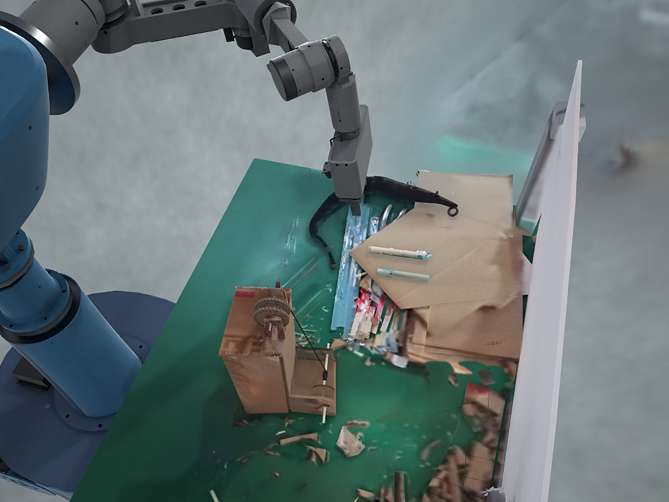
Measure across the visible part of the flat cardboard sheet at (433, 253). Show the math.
Physical size ≈ 31.0 cm
Opposite edges: (356, 262), (515, 244)
Size in pixels = √((515 − 356)² + (262 − 244)²) = 160 px
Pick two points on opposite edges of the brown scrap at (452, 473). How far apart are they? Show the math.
Physical size ≈ 4.0 cm
Opposite edges: (437, 467), (463, 478)
Size in pixels = √((463 − 437)² + (478 − 467)²) = 28 px
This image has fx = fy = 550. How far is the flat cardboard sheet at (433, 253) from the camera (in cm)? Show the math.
Distance = focal length × physical size / size in pixels = 550 × 31.0 / 160 = 106.6 cm
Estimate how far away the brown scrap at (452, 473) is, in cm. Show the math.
Distance = focal length × physical size / size in pixels = 550 × 4.0 / 28 = 78.6 cm
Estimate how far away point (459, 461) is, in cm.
84.8
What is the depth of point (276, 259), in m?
1.076
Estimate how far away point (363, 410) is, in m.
0.900
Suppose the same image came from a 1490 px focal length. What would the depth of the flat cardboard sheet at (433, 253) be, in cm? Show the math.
Distance = focal length × physical size / size in pixels = 1490 × 31.0 / 160 = 288.7 cm
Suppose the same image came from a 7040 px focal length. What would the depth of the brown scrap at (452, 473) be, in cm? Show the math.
Distance = focal length × physical size / size in pixels = 7040 × 4.0 / 28 = 1005.7 cm
